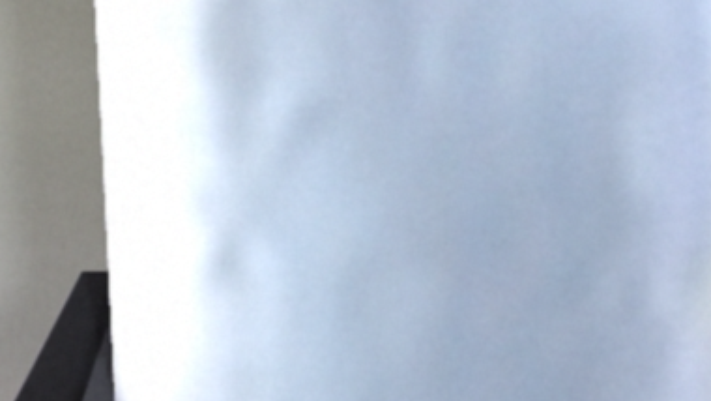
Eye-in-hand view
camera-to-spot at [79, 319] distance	11.0 cm.
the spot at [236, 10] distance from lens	9.3 cm.
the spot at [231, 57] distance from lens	9.4 cm.
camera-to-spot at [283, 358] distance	9.8 cm.
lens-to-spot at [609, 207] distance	9.5 cm.
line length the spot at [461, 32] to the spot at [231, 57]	1.9 cm.
